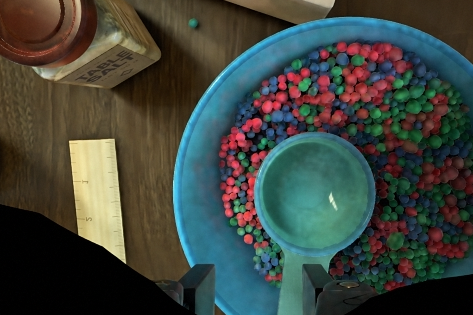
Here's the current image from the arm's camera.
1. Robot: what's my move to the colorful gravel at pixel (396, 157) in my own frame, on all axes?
0.075 m right, 0.054 m up and 0.073 m forward in the hand's frame.
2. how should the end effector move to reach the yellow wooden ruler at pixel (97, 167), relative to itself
Estimate: 0.108 m left, 0.051 m up and 0.114 m forward.
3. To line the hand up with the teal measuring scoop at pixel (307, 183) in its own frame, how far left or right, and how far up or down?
The sideways and vertical offset from the gripper's axis to the teal measuring scoop at pixel (307, 183) is 0.026 m right and 0.039 m up.
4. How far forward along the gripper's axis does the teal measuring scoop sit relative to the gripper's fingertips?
0.082 m.
